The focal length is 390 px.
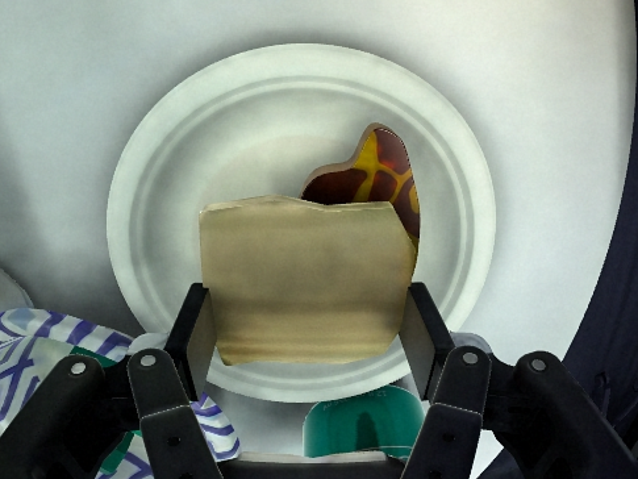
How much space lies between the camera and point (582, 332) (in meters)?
1.210

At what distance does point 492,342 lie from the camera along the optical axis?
0.608 feet

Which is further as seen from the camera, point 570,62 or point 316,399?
point 316,399

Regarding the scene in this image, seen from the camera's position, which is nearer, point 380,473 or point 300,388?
point 380,473

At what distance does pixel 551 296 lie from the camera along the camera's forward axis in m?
0.176

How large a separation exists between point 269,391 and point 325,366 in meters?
0.028

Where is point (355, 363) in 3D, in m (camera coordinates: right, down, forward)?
(0.017, 0.057, 0.171)

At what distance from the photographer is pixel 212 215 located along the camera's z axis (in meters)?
0.113

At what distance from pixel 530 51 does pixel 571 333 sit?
0.515 ft

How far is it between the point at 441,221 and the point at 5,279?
21.1cm

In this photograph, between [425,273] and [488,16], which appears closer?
[488,16]

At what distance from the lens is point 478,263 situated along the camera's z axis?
0.477 ft

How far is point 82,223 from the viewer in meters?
0.146

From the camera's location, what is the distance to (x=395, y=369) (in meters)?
0.165

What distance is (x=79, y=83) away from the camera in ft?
0.399

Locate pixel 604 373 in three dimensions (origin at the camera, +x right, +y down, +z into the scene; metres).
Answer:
(1.240, 0.602, 1.308)

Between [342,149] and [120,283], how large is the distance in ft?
0.332
